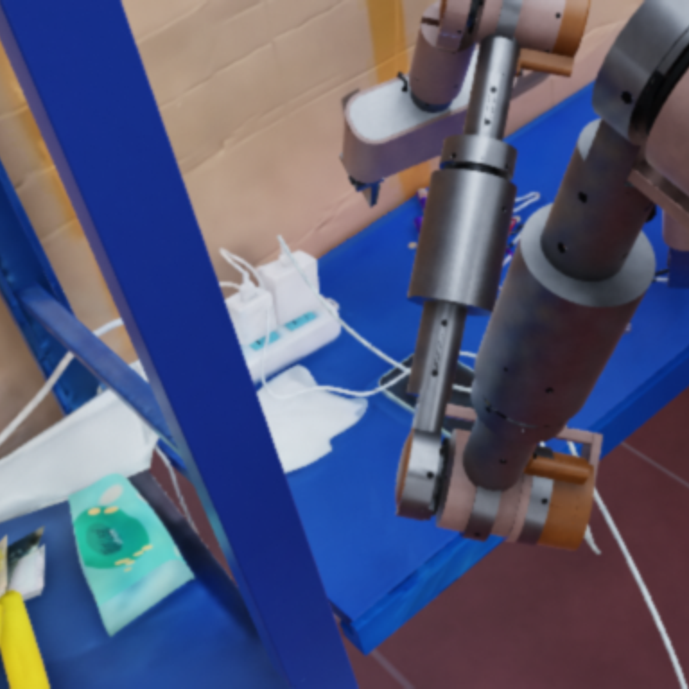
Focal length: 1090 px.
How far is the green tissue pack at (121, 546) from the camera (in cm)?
90.0
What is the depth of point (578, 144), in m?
0.472
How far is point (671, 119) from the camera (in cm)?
39.3
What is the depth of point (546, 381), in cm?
56.1
